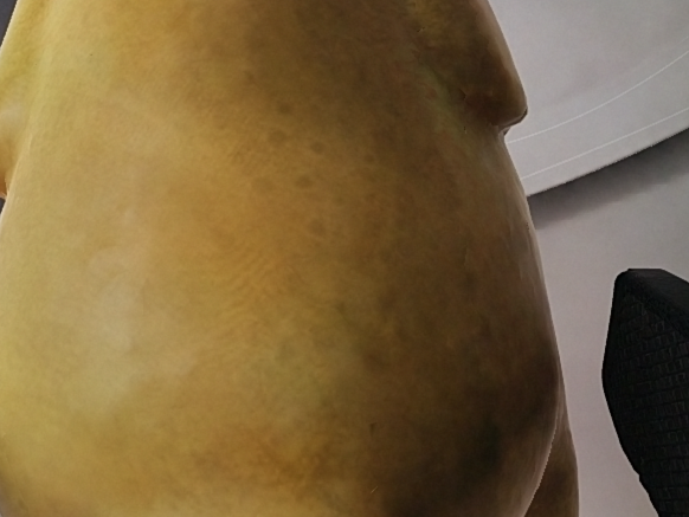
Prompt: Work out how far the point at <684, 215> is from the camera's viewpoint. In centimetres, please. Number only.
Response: 29.9

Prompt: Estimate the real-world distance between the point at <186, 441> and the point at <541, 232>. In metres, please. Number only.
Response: 0.269

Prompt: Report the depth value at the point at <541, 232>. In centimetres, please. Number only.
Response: 33.8

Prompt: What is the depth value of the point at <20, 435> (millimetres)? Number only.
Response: 95

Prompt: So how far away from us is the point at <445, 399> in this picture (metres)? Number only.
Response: 0.093

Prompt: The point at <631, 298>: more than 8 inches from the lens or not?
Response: No.

